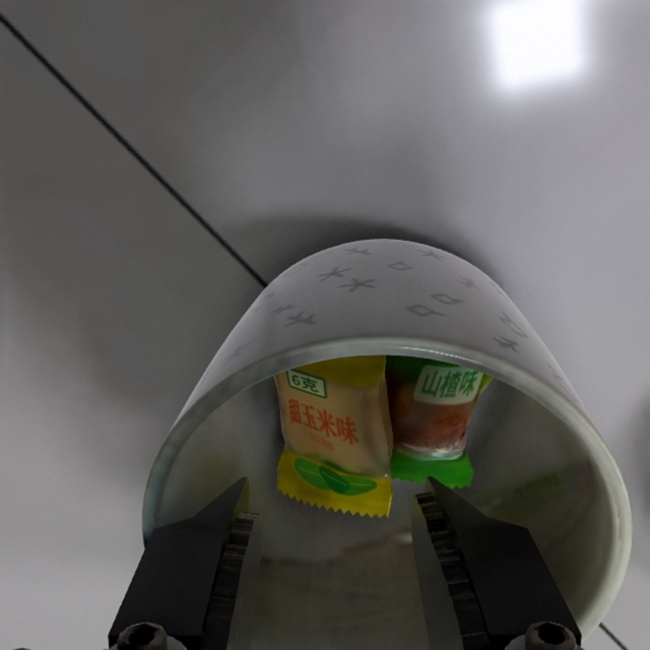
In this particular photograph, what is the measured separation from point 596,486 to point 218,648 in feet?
0.235

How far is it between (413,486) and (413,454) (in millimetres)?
26

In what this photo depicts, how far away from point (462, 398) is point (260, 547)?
54 millimetres

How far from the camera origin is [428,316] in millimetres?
124

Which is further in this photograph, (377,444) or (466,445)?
(466,445)

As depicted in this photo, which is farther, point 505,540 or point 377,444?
point 377,444

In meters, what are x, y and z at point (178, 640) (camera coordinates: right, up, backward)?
(-0.018, -0.038, -0.093)

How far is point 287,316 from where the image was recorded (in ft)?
0.435

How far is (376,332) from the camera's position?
0.117 metres

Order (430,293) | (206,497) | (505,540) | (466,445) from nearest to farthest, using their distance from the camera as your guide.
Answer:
1. (505,540)
2. (430,293)
3. (206,497)
4. (466,445)

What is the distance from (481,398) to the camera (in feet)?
0.619

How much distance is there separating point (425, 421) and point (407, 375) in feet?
0.039

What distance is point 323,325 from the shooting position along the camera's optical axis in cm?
12.2

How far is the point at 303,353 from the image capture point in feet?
0.382

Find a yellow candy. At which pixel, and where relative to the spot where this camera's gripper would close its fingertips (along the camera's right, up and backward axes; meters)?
(318, 469), offset (-0.004, 0.000, -0.021)

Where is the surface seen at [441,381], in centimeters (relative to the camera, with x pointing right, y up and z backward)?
(2.5, -1.2, -16.5)

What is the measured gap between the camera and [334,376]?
0.161m

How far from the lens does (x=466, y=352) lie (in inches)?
4.52
